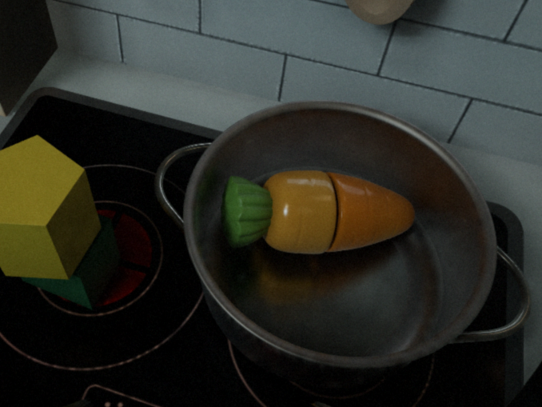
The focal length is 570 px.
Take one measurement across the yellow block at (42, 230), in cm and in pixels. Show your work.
Actual size ≈ 5.4 cm
Endpoints: (8, 147), (63, 279)
Size in pixels = √((63 - 8)² + (279 - 147)²) = 143 px
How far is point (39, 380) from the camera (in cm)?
23.6
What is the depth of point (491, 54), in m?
0.271
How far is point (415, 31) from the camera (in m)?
0.275
